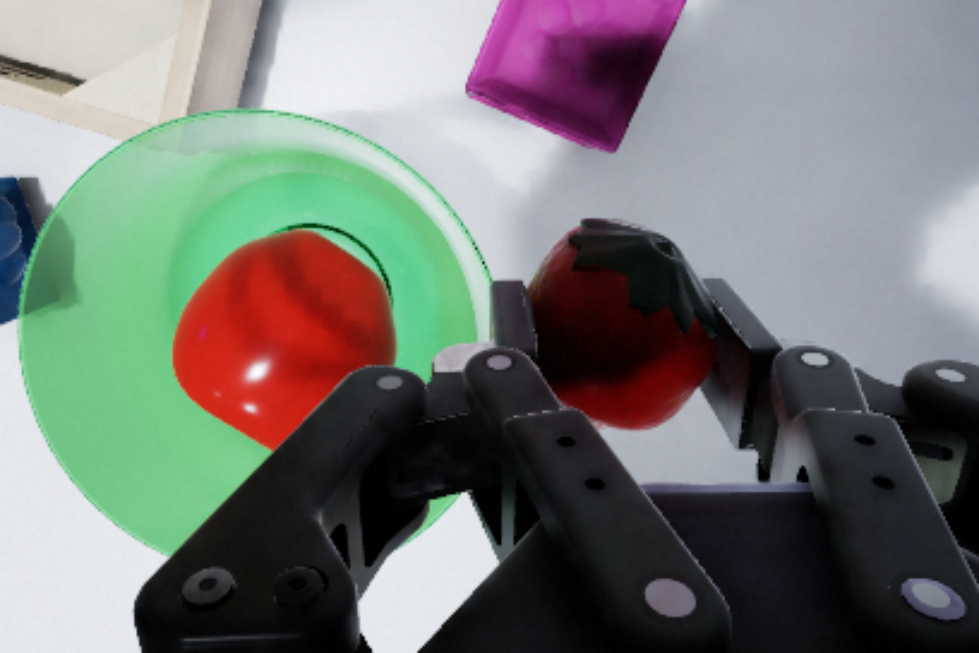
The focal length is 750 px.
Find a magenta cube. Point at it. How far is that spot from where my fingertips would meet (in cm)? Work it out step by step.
Where the fingertips would meet: pixel (603, 314), depth ~ 17.3 cm
Magenta cube: pixel (589, 58), depth ~ 24.1 cm
Ahead = object depth - fingertip depth = 24.1 - 17.3 = 6.8 cm
Right of the fingertips ~ 1.1 cm
Down from the fingertips ~ -8.0 cm
Total distance = sqrt(ahead**2 + right**2 + down**2) = sqrt(6.8**2 + 1.1**2 + (-8.0)**2) = 10.6 cm
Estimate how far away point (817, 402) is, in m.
0.11
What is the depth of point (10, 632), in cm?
35.4
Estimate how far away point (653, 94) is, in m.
0.29
